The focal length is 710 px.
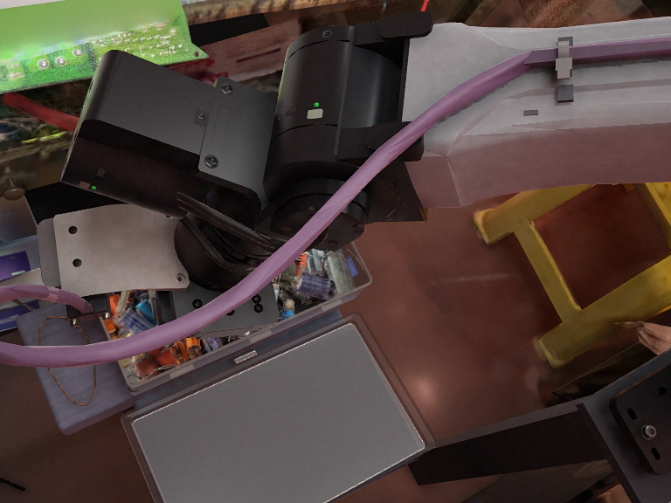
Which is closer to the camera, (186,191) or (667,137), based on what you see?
(667,137)

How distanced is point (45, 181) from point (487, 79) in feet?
1.66

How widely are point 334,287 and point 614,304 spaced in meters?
0.84

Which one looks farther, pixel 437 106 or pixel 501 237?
pixel 501 237

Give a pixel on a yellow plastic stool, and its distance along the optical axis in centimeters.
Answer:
(600, 322), 127.2 centimeters

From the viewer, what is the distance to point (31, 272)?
37.83 inches

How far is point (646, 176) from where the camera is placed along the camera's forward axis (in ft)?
0.89

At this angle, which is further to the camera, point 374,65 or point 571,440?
point 571,440

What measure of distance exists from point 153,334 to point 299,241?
5.6 cm

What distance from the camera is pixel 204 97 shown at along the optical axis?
0.32 m

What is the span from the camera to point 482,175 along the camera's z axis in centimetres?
27.3

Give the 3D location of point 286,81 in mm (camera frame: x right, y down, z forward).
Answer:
(-21, -71, 297)

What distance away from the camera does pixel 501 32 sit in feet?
0.88

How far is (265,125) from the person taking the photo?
1.068 ft

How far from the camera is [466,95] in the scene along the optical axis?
0.833 feet

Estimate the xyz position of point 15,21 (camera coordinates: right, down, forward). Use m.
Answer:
(-0.219, -0.158, 0.484)

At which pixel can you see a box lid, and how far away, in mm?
(278,401), 543 mm

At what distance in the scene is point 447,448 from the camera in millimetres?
1080

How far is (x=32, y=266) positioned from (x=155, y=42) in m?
0.55
